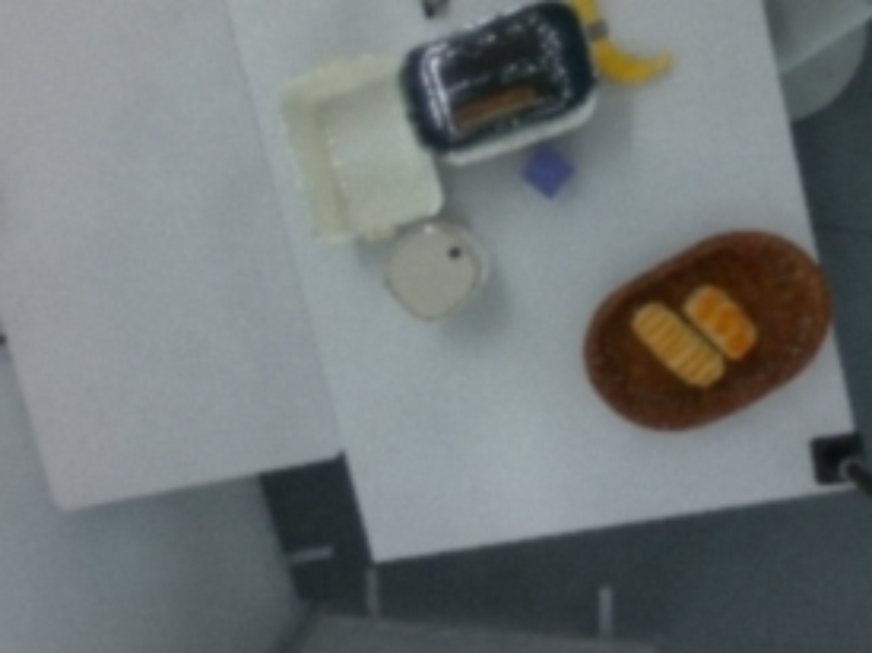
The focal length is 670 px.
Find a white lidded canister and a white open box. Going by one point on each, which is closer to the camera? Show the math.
White lidded canister: pixel (416, 283), depth ≈ 95.2 cm
White open box: pixel (353, 141), depth ≈ 108.2 cm
Comparison: 95.2 < 108.2
Closer: white lidded canister
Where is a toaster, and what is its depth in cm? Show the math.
Position in the image: (451, 68)
Opposite edges: (406, 117), (592, 50)
Span in pixels = sqrt((592 - 406)^2 + (117 - 50)^2) = 198 px
Actual span ≈ 25.3 cm
Depth = focal length * actual span / span in pixels = 670 * 25.3 / 198 = 85.6 cm
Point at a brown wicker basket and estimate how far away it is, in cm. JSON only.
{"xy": [638, 369], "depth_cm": 103.9}
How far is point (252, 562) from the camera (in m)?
1.815
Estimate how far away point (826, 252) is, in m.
1.683
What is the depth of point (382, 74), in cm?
103.4
